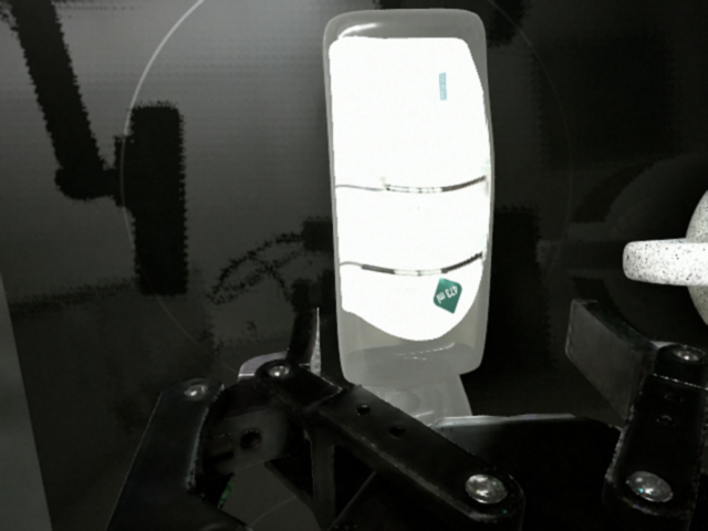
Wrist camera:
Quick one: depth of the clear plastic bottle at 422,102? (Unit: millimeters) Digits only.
189
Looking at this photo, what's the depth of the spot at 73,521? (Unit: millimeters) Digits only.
250
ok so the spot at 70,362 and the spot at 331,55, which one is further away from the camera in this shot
spot at 70,362
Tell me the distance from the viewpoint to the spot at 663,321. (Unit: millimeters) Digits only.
250
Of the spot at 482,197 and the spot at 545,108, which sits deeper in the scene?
spot at 545,108
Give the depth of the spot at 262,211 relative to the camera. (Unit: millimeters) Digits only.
242
